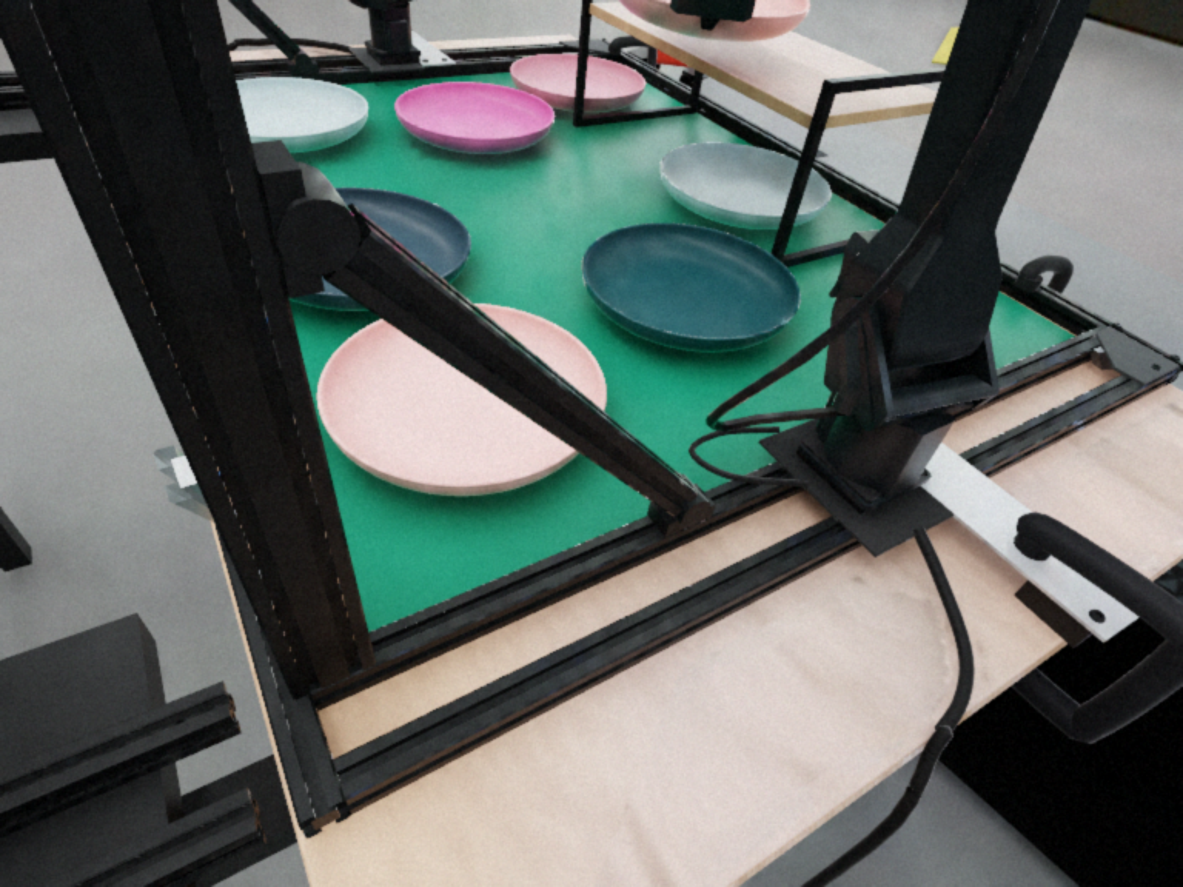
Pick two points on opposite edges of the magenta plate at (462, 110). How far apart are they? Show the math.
Physical span ~ 20.0 cm
Edges: (397, 117), (554, 117)
Span in the image = 554 - 397 = 157 px
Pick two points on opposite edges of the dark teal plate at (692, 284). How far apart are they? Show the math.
Physical span ~ 19.8 cm
Edges: (582, 266), (797, 309)
Span in the image = sqrt((797 - 582)**2 + (309 - 266)**2) = 219 px
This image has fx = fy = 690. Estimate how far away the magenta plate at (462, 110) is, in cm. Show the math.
Depth = focal length * physical span / span in the image = 690 * 20.0 / 157 = 87.9 cm
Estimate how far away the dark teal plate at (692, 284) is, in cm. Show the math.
Depth = focal length * physical span / span in the image = 690 * 19.8 / 219 = 62.4 cm
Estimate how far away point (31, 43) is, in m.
0.135
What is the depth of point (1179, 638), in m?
0.373
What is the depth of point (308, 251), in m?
0.188
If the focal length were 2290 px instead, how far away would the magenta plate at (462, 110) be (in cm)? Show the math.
Depth = focal length * physical span / span in the image = 2290 * 20.0 / 157 = 291.7 cm
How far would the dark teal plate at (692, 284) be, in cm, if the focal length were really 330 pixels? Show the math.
Depth = focal length * physical span / span in the image = 330 * 19.8 / 219 = 29.8 cm
